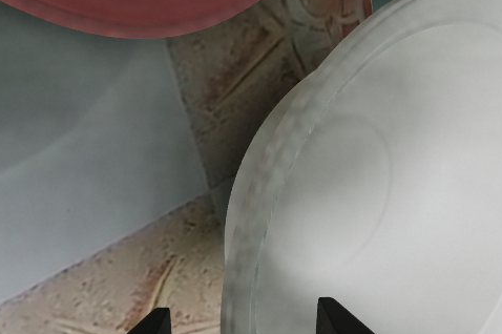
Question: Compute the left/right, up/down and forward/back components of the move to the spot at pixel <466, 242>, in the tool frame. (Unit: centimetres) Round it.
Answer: Right by 8 centimeters, down by 3 centimeters and forward by 8 centimeters.

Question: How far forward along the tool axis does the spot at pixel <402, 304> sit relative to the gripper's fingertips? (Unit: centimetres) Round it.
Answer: 7 centimeters.

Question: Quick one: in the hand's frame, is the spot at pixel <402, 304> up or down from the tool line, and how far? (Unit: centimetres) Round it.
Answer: Down by 5 centimeters.

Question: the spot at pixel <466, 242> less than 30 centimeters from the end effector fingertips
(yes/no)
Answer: Yes.

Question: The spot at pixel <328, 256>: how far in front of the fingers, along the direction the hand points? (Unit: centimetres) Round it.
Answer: 6 centimeters.

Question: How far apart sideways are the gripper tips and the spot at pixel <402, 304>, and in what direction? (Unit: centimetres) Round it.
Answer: Right by 6 centimeters.

